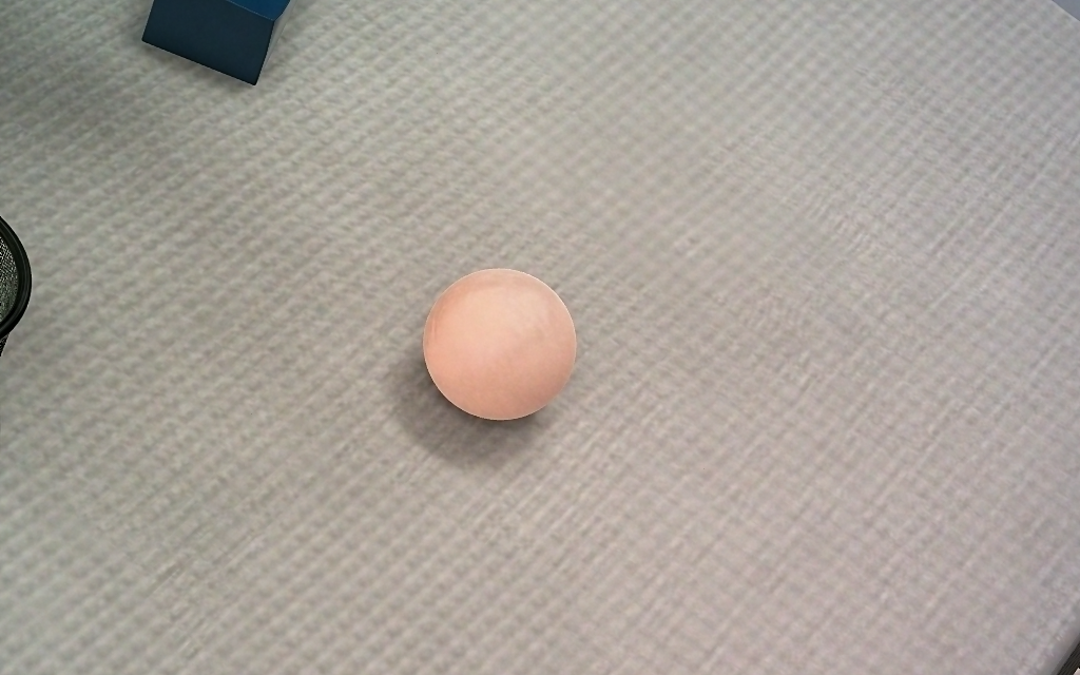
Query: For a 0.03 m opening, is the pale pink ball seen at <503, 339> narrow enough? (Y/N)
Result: N.
